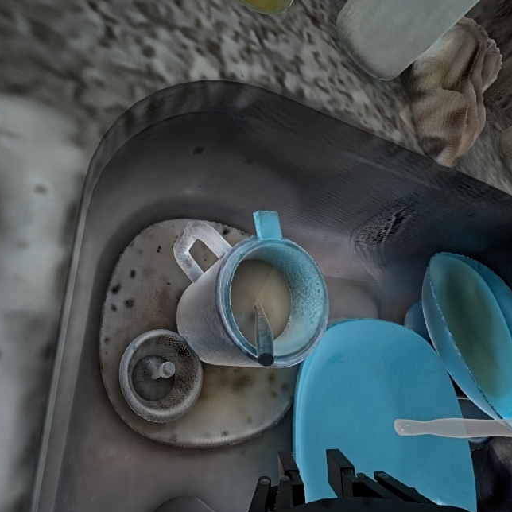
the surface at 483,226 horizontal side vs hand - right
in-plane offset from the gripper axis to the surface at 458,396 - 23.5 centimetres to the right / 1.3 centimetres down
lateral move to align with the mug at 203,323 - 6.1 centimetres to the left
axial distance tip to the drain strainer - 3.3 centimetres
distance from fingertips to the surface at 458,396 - 30.3 centimetres
